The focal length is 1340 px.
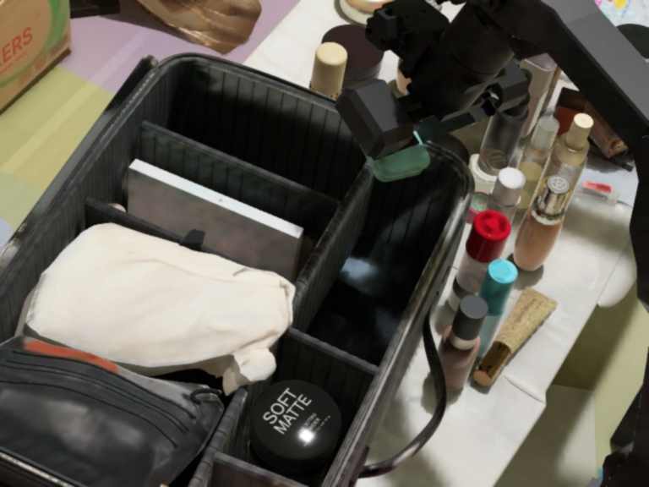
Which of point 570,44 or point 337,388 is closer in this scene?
point 570,44

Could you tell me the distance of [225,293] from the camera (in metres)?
1.147

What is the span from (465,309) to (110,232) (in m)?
0.327

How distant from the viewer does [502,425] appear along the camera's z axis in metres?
1.290

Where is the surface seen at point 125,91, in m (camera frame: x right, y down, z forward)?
(-0.191, -0.145, 1.285)

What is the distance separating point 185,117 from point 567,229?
0.428m

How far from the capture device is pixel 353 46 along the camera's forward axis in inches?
60.22

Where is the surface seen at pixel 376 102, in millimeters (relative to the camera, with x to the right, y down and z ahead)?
(43, -116, 1106)

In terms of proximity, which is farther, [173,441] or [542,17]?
[173,441]

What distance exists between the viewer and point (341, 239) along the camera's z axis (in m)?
1.290

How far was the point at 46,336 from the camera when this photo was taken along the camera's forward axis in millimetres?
1127

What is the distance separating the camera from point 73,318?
1.133 metres

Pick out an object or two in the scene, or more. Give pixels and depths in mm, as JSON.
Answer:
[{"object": "black round powder compact", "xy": [283, 422], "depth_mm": 1112}, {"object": "cream cloth pouch", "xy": [139, 286], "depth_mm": 1146}]

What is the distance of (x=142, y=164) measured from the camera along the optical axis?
128.7cm

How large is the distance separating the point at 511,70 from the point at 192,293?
1.130 feet

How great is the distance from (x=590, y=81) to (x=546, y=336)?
444 millimetres

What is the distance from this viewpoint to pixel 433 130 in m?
1.225
